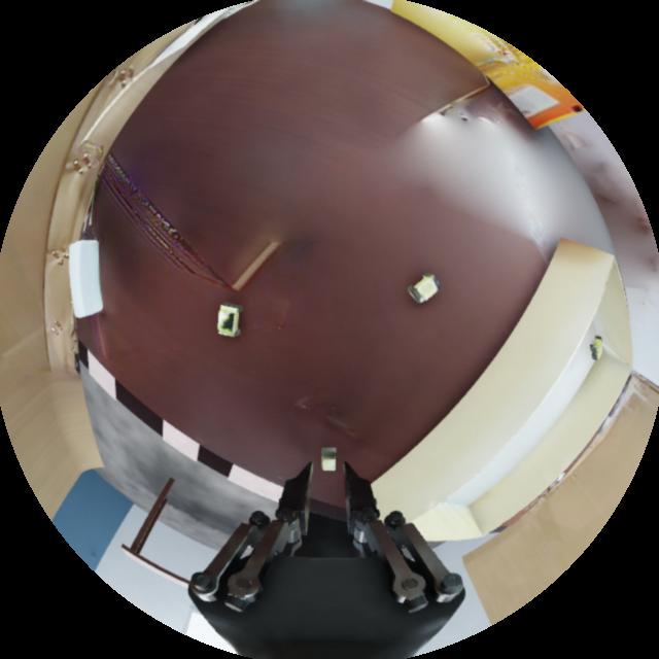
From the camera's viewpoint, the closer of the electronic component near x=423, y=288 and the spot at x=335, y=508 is the electronic component near x=423, y=288.
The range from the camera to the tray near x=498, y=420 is 103 mm.
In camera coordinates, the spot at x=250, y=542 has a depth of 62 mm.
